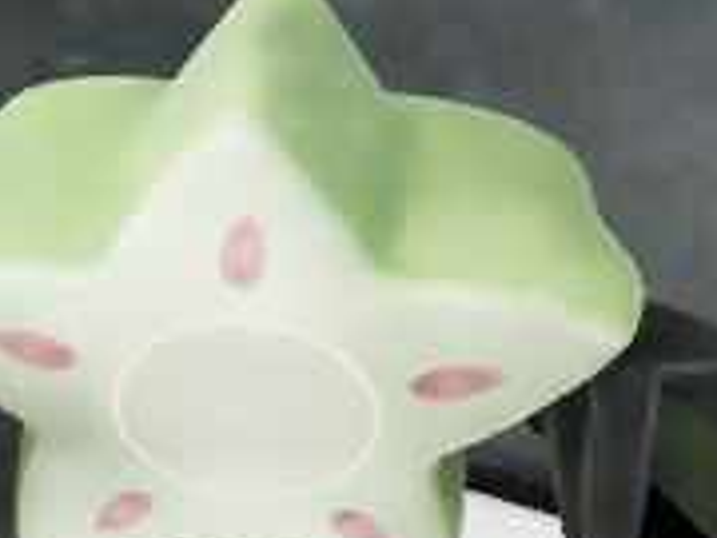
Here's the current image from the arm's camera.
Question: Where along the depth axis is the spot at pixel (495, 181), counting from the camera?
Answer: Roughly 125 millimetres from the viewpoint.

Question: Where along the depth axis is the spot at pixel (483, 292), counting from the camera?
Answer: Roughly 116 millimetres from the viewpoint.

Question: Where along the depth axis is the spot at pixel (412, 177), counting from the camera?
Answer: Roughly 123 millimetres from the viewpoint.

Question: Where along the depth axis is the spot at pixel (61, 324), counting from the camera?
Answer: Roughly 118 millimetres from the viewpoint.

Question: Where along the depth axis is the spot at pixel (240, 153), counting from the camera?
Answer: Roughly 107 millimetres from the viewpoint.

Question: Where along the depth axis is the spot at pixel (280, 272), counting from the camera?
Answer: Roughly 114 millimetres from the viewpoint.

